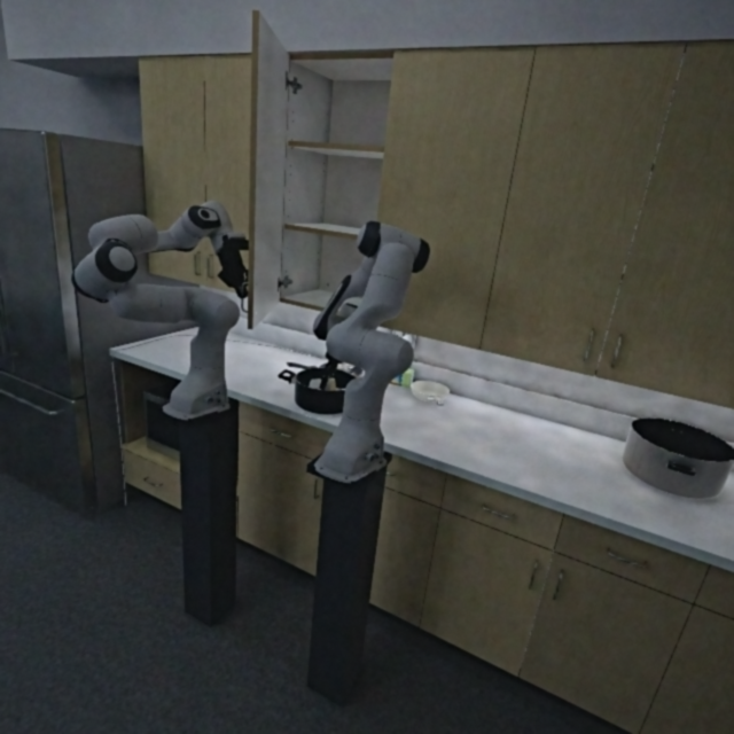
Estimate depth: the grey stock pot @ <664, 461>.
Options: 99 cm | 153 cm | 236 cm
153 cm
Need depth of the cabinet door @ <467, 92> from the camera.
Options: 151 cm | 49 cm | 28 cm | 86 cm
151 cm
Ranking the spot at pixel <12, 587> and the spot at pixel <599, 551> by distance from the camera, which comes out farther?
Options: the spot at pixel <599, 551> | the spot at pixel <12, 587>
the spot at pixel <12, 587>
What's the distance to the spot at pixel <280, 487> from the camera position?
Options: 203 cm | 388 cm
203 cm
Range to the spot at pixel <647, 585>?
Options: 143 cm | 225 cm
143 cm
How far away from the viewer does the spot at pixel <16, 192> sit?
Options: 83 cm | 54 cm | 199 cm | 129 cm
199 cm
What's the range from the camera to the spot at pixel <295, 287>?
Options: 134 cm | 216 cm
216 cm
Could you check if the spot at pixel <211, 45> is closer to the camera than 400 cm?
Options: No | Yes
Yes
